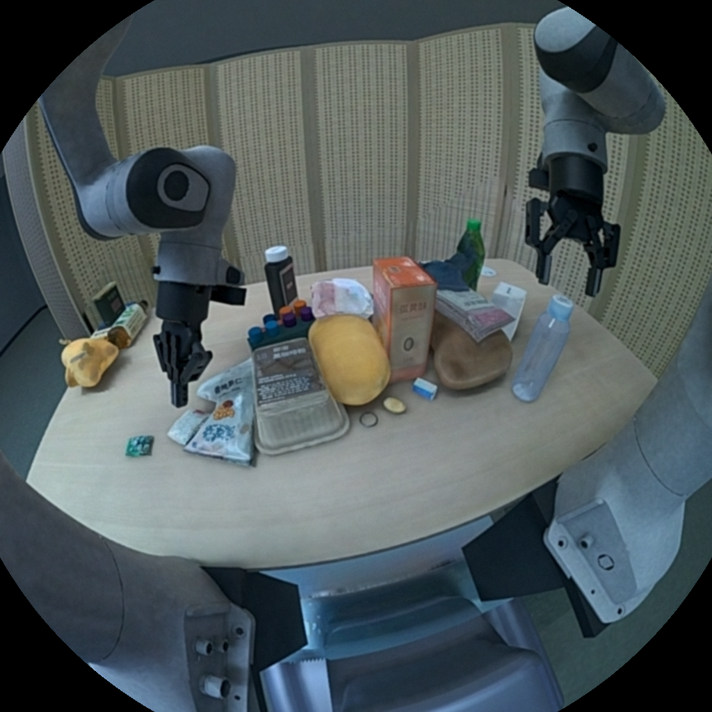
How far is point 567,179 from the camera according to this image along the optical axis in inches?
8.41

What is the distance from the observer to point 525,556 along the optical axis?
0.898ft

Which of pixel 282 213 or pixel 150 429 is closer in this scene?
pixel 150 429

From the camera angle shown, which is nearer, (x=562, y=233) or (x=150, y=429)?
(x=562, y=233)

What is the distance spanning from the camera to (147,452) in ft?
1.071

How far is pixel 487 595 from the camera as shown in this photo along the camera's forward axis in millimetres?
365

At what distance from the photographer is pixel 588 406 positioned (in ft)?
1.186

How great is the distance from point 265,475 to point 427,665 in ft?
1.079

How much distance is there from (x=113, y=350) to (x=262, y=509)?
0.489m

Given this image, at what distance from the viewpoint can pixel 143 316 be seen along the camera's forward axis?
2.007 ft

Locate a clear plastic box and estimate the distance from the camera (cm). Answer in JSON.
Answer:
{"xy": [307, 416], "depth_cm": 33.5}

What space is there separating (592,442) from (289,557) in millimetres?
445

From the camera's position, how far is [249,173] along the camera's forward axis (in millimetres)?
1134

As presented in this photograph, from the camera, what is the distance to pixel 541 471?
0.294 meters

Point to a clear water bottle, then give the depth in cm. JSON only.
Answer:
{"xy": [545, 361], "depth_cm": 32.6}

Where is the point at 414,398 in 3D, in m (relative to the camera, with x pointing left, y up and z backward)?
(-0.086, -0.062, -0.408)

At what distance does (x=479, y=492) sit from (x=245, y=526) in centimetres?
27.5

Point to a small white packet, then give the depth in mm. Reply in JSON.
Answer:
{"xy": [178, 430], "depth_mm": 353}

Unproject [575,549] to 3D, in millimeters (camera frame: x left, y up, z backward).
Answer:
(-239, -211, -188)

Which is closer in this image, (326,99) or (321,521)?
(321,521)

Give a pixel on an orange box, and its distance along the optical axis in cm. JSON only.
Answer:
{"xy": [407, 286], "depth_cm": 33.0}
